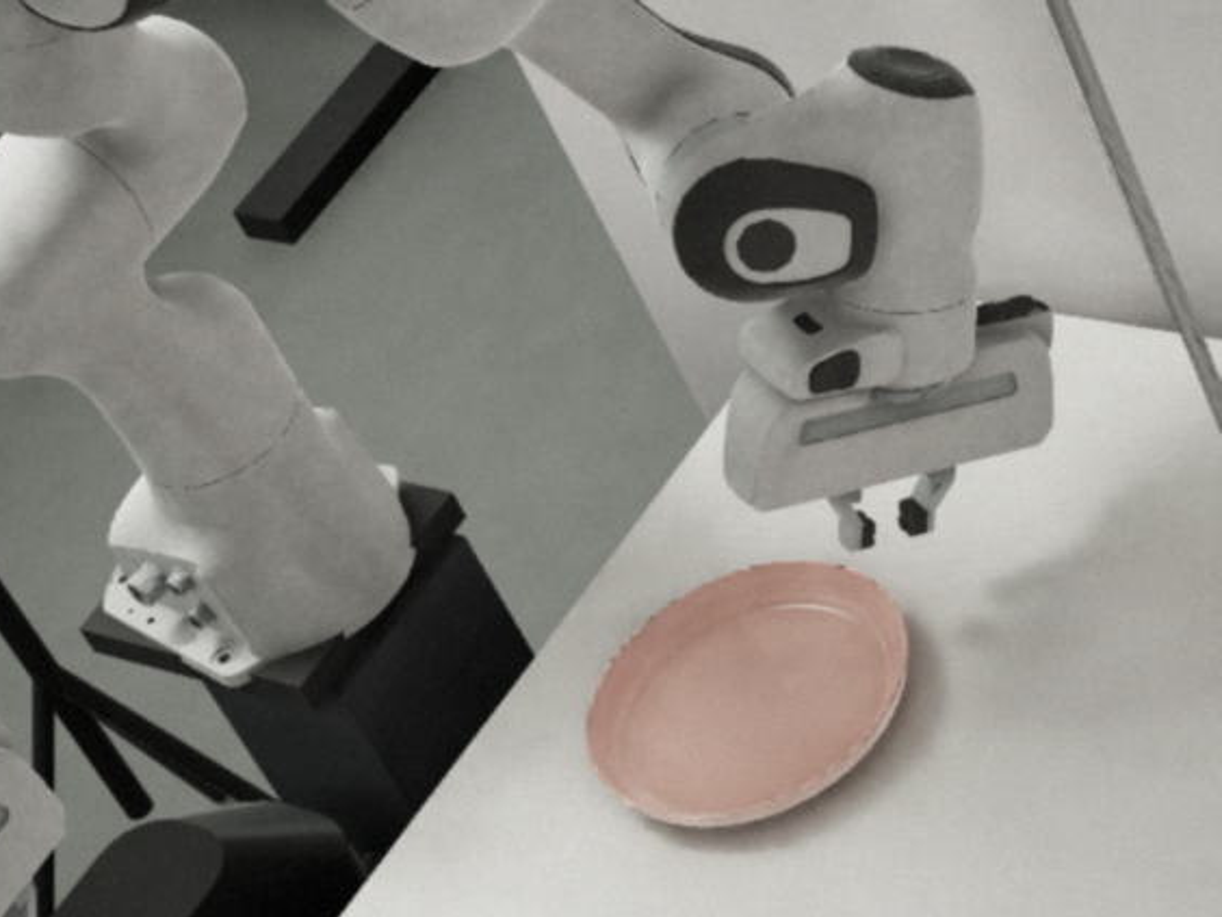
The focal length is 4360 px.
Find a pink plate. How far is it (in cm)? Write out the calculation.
Pixel: (713, 703)
Endpoints: (595, 771), (903, 617)
Size in the image = sqrt((903 - 595)^2 + (771 - 617)^2) = 344 px
Physical size ≈ 20.0 cm
Depth = focal length * physical size / size in the image = 4360 * 20.0 / 344 = 253.5 cm
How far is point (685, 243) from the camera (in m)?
2.37
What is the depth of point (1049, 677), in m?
2.47
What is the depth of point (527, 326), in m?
4.18
